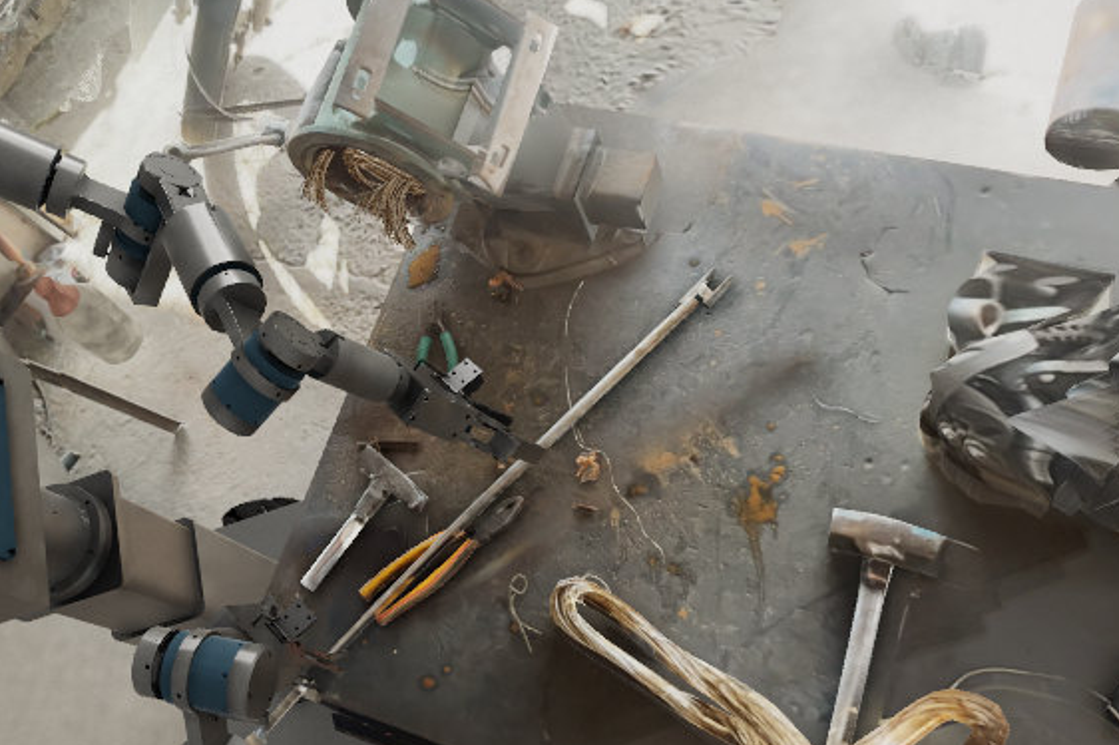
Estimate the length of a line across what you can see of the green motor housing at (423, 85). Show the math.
Physical size ≈ 22.1 cm
Opposite edges: (342, 54), (525, 124)
Apparent size = √((525 - 342)² + (124 - 54)²) = 196 px
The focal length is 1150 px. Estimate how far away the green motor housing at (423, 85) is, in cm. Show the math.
Depth = focal length · physical size / apparent size = 1150 · 22.1 / 196 = 129.7 cm
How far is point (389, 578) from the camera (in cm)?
133.9
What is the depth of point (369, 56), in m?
1.126
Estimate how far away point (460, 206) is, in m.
1.451
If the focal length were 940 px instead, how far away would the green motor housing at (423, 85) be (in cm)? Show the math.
Depth = focal length · physical size / apparent size = 940 · 22.1 / 196 = 106.0 cm
